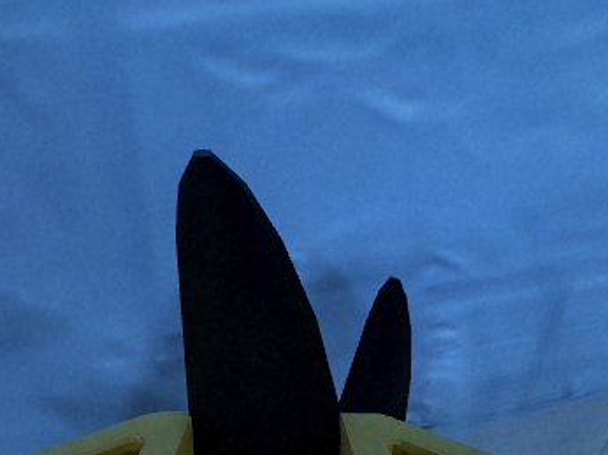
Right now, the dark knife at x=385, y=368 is six centimetres from the gripper tips.
